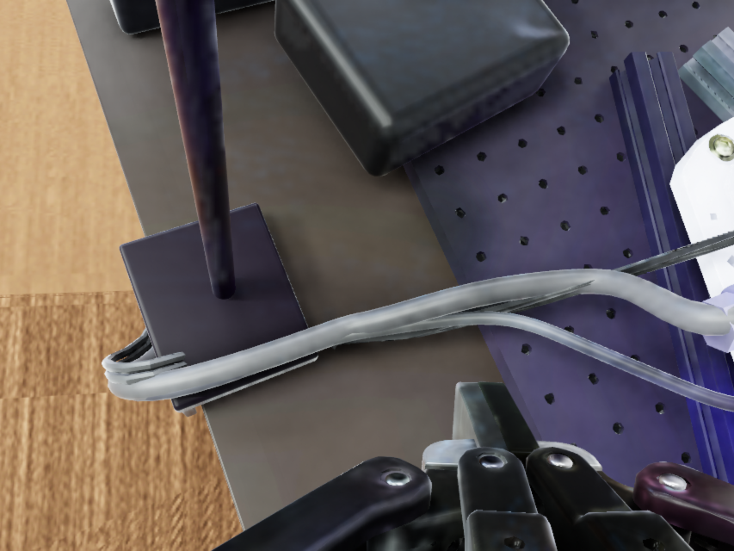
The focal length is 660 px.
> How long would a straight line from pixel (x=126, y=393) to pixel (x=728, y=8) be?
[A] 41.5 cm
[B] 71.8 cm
[A]
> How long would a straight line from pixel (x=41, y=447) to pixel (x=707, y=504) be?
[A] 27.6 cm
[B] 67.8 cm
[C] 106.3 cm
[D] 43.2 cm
[C]
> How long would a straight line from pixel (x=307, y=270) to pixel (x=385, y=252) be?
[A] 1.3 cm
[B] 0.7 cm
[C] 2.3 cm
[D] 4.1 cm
[D]
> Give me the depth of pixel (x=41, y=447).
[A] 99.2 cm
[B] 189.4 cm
[A]
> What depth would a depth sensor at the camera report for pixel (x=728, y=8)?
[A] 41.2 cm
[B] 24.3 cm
[A]
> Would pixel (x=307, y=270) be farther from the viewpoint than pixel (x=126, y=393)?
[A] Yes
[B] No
[A]
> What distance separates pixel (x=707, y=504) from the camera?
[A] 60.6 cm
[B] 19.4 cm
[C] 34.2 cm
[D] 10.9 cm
[D]
